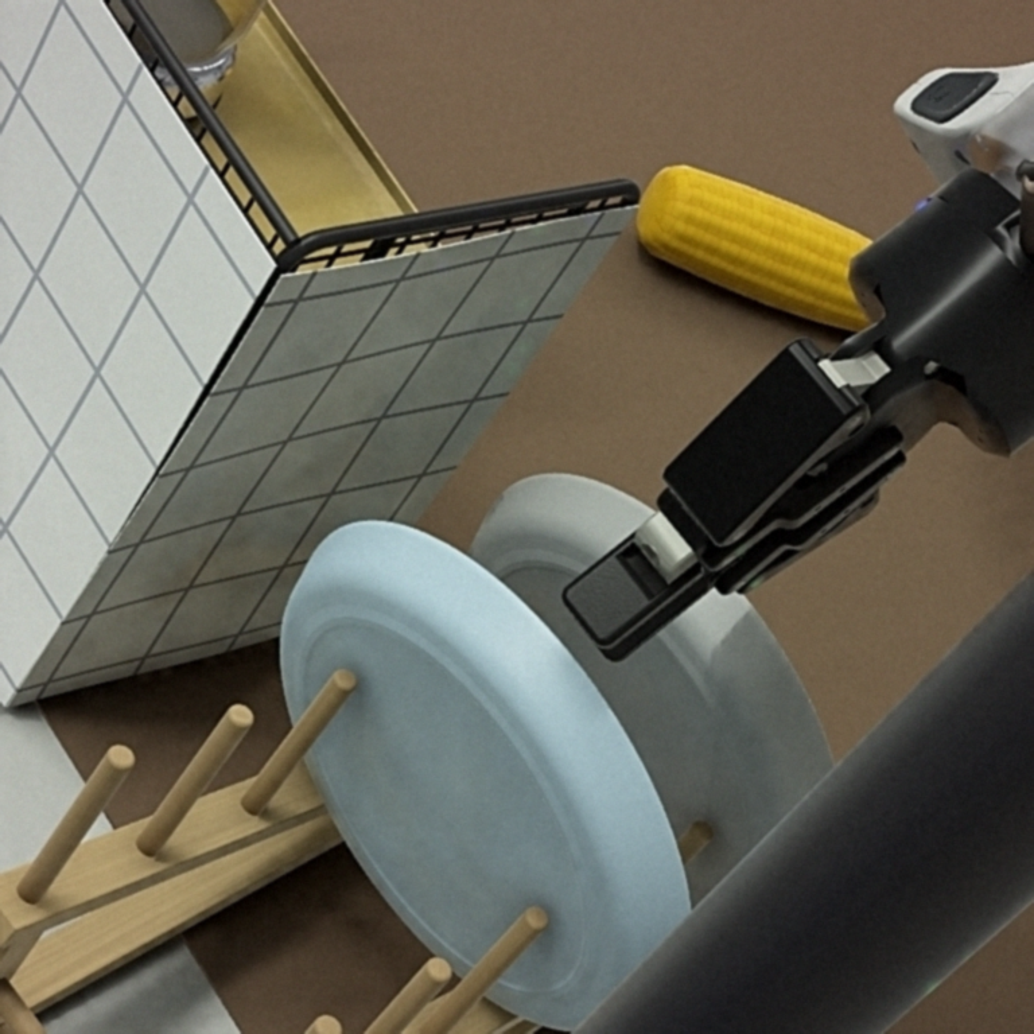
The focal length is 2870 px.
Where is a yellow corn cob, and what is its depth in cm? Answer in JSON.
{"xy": [797, 279], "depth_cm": 136.3}
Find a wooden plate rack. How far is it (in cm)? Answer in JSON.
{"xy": [268, 812], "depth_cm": 97.0}
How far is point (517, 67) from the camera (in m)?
1.418
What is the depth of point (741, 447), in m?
0.796
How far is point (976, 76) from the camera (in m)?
0.882
